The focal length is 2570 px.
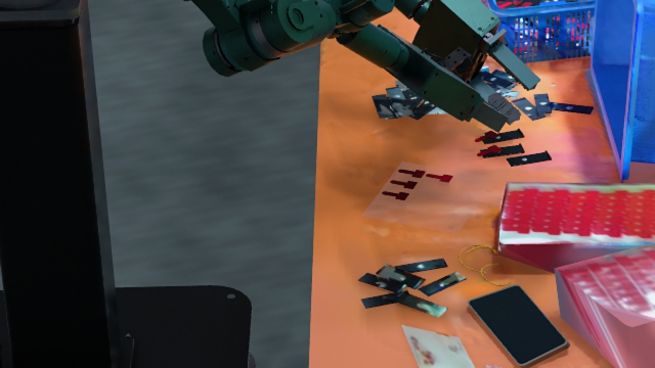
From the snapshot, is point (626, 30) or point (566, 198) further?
point (626, 30)

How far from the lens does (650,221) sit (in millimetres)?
3268

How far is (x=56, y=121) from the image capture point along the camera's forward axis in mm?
3415

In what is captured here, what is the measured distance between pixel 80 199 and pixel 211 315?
16.90 inches

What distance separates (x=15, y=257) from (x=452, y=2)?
693mm

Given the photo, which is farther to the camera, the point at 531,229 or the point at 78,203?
the point at 78,203

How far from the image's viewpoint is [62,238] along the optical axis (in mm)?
3509

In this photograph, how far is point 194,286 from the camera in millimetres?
3903

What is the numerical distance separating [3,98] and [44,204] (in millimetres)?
170

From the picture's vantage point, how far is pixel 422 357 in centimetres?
308.4

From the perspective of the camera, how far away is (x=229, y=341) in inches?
148.49

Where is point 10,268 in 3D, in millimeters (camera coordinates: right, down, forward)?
(-436, 116, 3535)

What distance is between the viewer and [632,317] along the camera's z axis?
303.4cm

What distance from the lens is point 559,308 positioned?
10.321ft

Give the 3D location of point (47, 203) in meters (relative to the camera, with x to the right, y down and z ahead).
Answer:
(-0.379, 0.027, 3.481)

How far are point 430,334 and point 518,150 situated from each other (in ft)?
1.51

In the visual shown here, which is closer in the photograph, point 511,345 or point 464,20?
point 511,345
